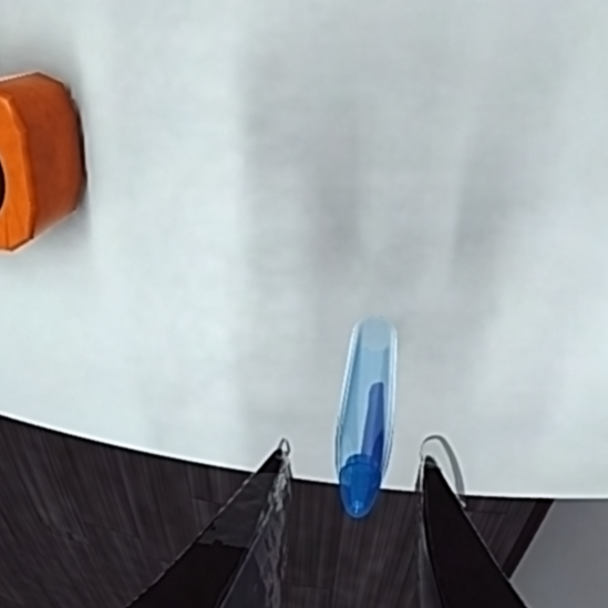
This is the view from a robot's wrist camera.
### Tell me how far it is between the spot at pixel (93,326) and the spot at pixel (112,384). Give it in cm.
2.5 cm

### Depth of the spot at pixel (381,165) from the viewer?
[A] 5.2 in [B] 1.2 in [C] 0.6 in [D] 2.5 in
[A]

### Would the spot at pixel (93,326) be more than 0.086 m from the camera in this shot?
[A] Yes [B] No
[A]

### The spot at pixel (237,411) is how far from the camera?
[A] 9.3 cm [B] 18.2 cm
[B]

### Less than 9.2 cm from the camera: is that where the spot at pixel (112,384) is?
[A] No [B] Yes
[A]

